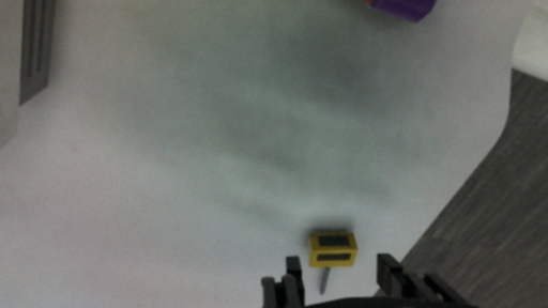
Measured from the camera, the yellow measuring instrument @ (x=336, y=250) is 20.9 centimetres away.
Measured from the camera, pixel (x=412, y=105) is 17.0 centimetres away.
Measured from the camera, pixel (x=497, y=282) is 155.1 centimetres away.
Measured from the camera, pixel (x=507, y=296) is 162.3 centimetres away.
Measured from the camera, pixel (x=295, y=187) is 19.9 centimetres away.
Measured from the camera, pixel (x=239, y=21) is 14.4 centimetres away.
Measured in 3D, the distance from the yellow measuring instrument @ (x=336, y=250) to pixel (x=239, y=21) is 14.8 centimetres.
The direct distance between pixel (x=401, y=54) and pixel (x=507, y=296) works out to 198.7 centimetres.
